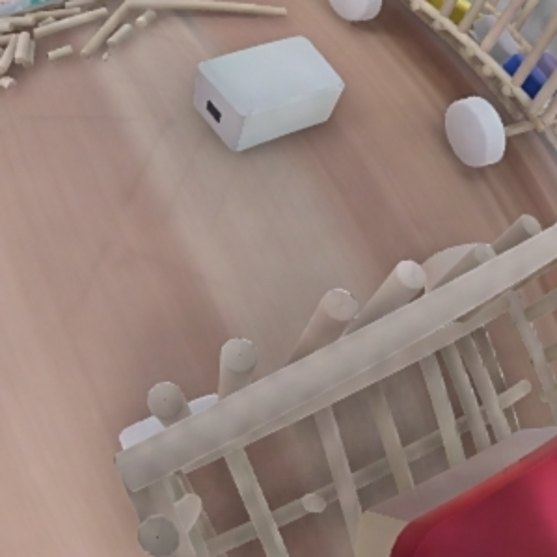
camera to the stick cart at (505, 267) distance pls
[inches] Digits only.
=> 2.6
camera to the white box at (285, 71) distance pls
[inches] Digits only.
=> 6.4
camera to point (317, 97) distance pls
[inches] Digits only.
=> 6.6
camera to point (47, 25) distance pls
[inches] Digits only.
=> 6.6
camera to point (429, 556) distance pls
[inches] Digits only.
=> 2.6
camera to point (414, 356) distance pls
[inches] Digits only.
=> 4.6
